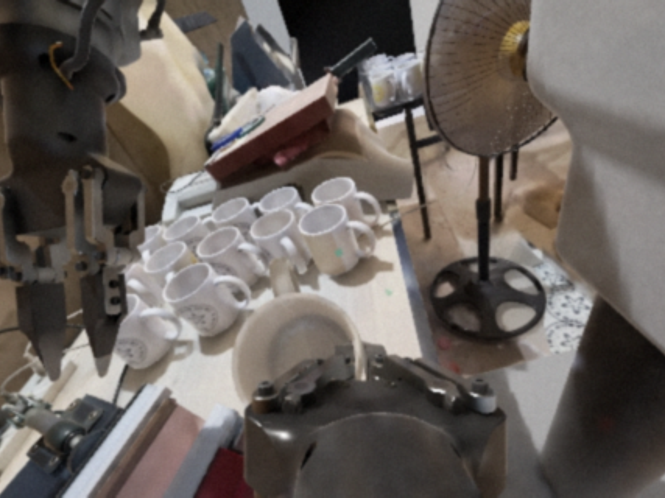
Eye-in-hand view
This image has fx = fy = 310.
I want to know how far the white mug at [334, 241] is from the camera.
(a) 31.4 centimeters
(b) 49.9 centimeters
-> (b) 49.9 centimeters
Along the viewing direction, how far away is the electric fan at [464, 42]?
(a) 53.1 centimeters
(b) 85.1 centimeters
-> (a) 53.1 centimeters
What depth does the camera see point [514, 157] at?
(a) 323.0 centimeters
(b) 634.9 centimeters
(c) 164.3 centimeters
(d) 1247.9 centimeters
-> (c) 164.3 centimeters
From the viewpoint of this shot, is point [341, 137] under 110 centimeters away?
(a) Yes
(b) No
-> (a) Yes
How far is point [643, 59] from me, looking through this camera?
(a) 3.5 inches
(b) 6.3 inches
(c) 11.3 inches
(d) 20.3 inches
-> (b) 6.3 inches
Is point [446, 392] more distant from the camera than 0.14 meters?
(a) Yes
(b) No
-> (b) No
